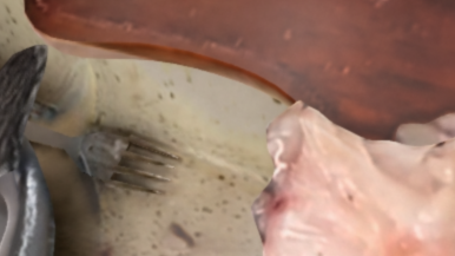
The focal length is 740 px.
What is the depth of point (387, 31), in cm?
21.0
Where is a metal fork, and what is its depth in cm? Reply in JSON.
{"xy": [87, 155], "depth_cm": 36.7}
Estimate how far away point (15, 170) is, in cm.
31.3
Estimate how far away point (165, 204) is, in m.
0.356
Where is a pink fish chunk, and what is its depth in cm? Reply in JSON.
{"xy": [345, 222], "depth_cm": 19.3}
